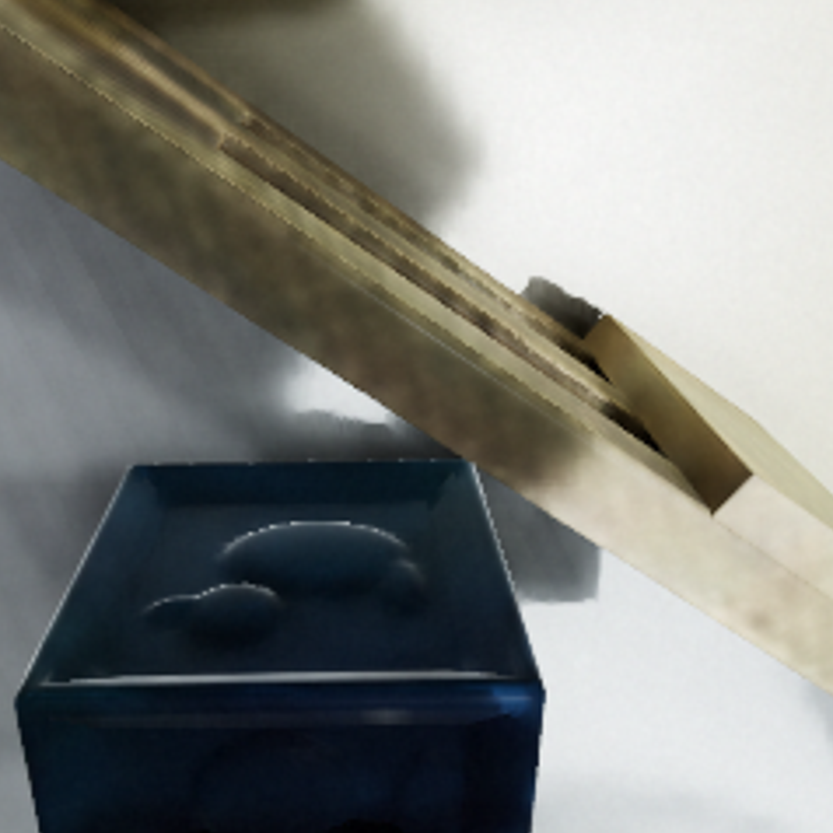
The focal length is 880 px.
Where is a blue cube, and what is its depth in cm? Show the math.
Pixel: (211, 673)
Opposite edges: (25, 751), (542, 744)
Size in pixels = √((542 − 25)² + (751 − 744)²) = 517 px
Physical size ≈ 5.3 cm
Depth = focal length × physical size ÷ size in pixels = 880 × 5.3 ÷ 517 = 9.0 cm
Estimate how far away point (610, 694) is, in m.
0.156
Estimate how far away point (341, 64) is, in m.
0.110
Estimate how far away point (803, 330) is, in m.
0.125
